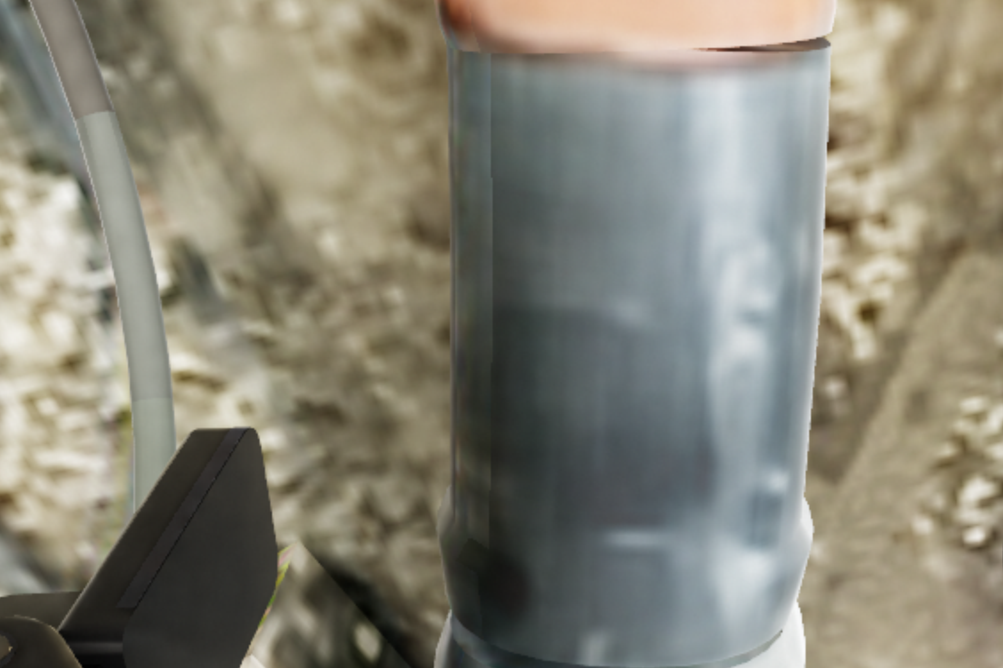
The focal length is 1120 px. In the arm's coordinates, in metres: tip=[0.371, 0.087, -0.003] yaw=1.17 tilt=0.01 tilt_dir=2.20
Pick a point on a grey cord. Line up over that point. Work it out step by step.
Grey cord: pixel (146, 375)
Where the gripper would land: (637, 393)
Gap right in the picture ≈ -0.071 m
Gap up in the picture ≈ -0.003 m
Picture right, in the arm's axes = (cos(yaw), sin(yaw)) = (cos(1.17), sin(1.17)) = (0.390, 0.921)
Picture up, in the arm's axes = (-sin(yaw), cos(yaw)) = (-0.921, 0.390)
Move = gap right × picture right + gap up × picture up = -0.071 × (0.390, 0.921) + (-0.003) × (-0.921, 0.390) = (-0.025, -0.067) m
Goal = tip + move = (0.371, 0.087) + (-0.025, -0.067) = (0.346, 0.020) m
Distance to move = √((-0.025)² + (-0.067)²) = 0.072 m
Lined up before the move (within 0.02 m)? 0.072 ≥ 0.02, so no
